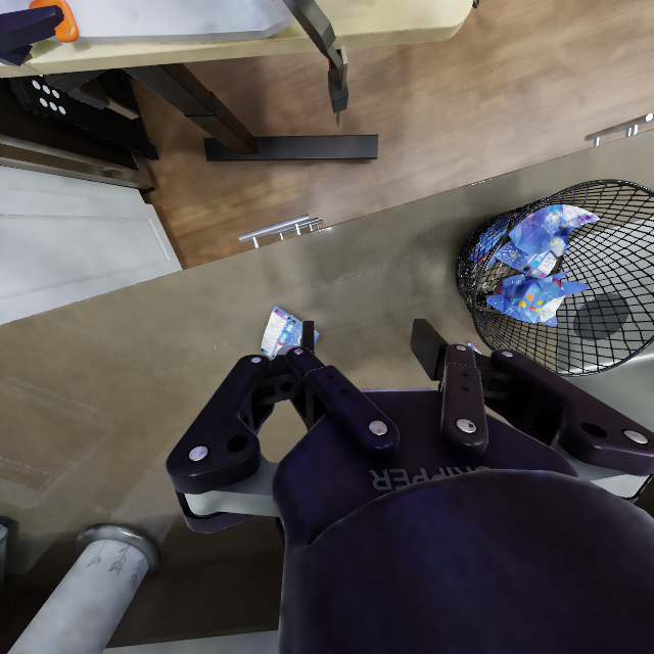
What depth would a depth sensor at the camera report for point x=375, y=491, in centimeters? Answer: Roughly 6 centimetres.
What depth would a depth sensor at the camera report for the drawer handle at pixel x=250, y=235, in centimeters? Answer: Roughly 44 centimetres.
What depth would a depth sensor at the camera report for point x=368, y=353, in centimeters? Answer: Roughly 39 centimetres.
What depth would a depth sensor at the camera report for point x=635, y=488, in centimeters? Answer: Roughly 8 centimetres.
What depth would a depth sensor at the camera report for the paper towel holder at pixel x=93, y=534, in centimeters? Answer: Roughly 54 centimetres.
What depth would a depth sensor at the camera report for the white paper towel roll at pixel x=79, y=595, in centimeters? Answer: Roughly 46 centimetres.
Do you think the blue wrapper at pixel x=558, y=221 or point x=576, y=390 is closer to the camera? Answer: That would be point x=576, y=390.
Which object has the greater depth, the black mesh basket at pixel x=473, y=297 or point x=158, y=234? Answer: Point x=158, y=234 is more distant.
